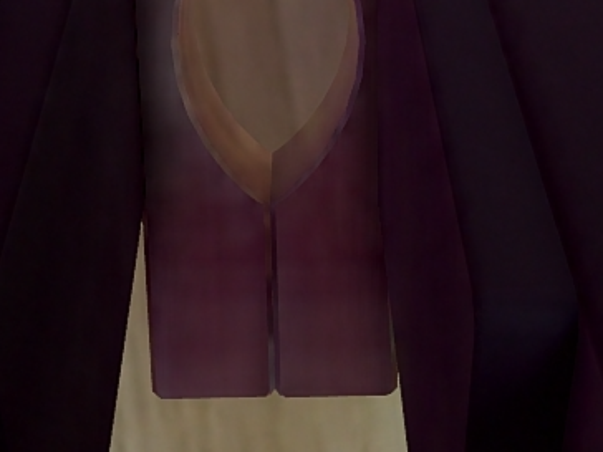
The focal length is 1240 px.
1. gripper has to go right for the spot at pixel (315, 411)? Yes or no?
Yes.
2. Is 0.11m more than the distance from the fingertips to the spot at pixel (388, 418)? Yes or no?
No.
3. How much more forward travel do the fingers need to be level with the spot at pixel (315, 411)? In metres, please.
0.132
